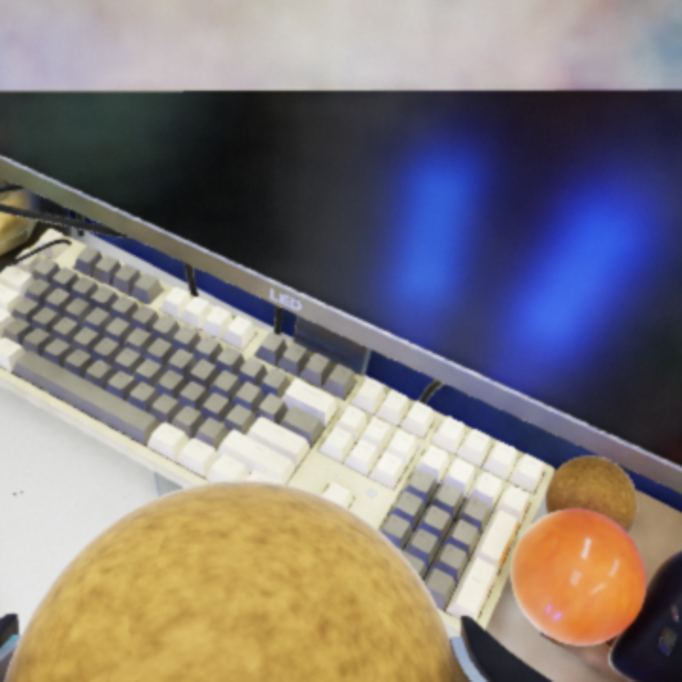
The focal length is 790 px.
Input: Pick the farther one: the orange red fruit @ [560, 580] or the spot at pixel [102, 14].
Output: orange red fruit @ [560, 580]
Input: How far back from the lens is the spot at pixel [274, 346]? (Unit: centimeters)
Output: 57.3
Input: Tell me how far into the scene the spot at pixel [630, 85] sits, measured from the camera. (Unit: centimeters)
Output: 2.4
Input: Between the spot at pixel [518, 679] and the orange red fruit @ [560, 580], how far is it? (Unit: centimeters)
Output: 37.2
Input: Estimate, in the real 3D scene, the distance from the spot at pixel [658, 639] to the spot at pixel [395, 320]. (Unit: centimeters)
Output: 23.9
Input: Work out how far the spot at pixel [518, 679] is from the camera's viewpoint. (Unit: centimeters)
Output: 9.4
